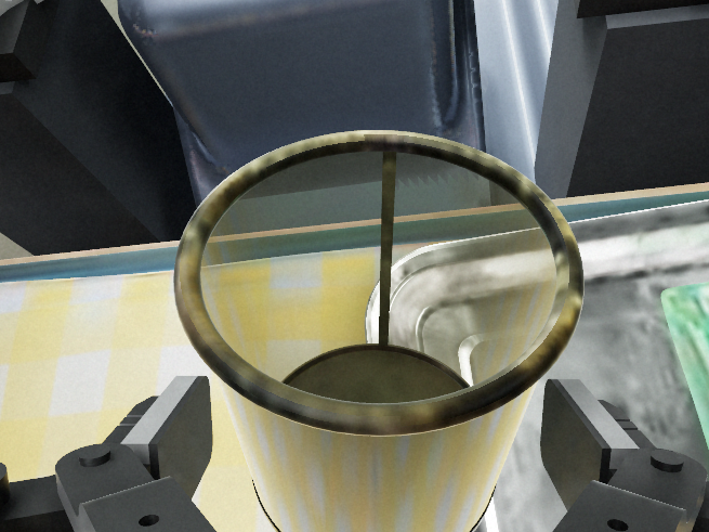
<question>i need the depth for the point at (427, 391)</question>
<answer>217 millimetres</answer>
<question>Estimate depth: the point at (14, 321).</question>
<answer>319 millimetres</answer>
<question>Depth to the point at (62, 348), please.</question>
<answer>307 millimetres</answer>
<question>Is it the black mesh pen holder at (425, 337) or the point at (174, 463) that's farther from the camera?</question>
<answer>the black mesh pen holder at (425, 337)</answer>
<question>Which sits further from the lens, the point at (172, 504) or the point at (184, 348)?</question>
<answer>the point at (184, 348)</answer>
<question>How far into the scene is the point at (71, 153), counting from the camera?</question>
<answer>453 millimetres</answer>
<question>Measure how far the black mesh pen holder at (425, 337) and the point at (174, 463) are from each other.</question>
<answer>117 millimetres</answer>
